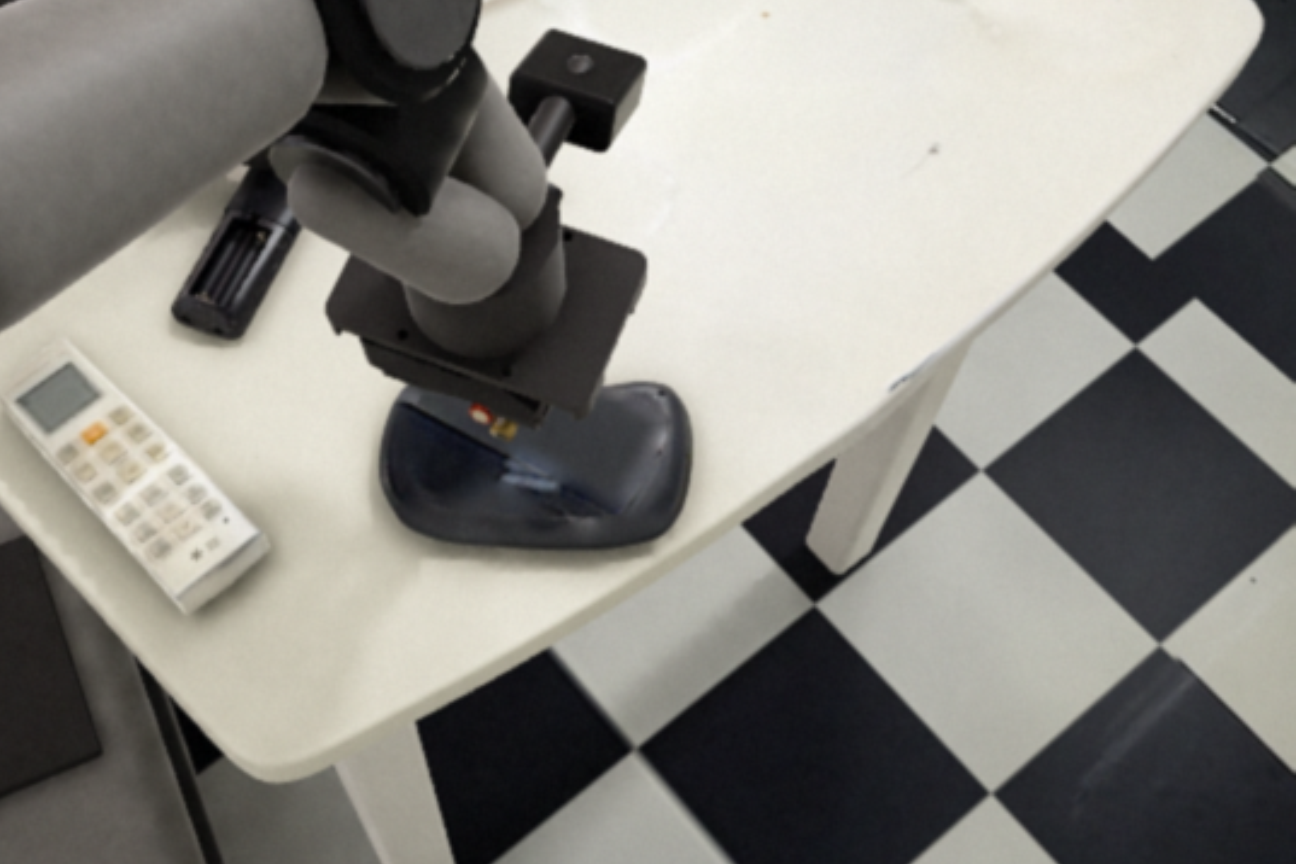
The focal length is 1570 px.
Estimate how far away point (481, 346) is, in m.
0.542
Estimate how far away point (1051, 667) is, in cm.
142.5
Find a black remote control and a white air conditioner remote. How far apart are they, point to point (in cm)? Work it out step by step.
Black remote control: pixel (242, 288), depth ~ 73.0 cm
White air conditioner remote: pixel (187, 544), depth ~ 66.7 cm
Difference in the image plane ~ 11.6 cm
Depth difference = 73.0 - 66.7 = 6.3 cm
Distance = sqrt(difference in the image plane**2 + depth difference**2) = sqrt(11.6**2 + 6.3**2) = 13.2 cm
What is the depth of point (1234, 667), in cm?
142.3
